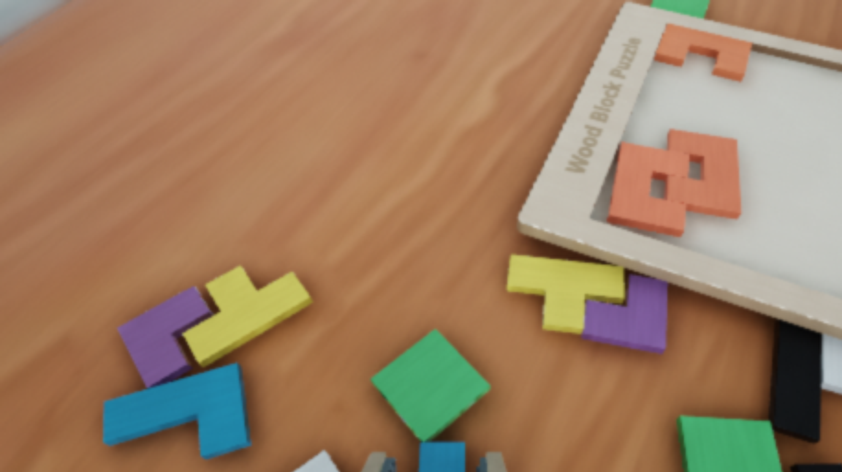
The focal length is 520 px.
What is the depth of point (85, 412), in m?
0.181
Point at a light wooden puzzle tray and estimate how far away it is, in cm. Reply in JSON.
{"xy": [791, 254], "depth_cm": 20.6}
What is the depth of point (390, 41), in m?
0.289
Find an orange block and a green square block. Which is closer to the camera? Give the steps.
Orange block: pixel (629, 190), depth ≈ 21.8 cm
Green square block: pixel (445, 384), depth ≈ 18.1 cm
Depths: 18.1 < 21.8
Answer: green square block
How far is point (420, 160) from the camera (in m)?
0.243
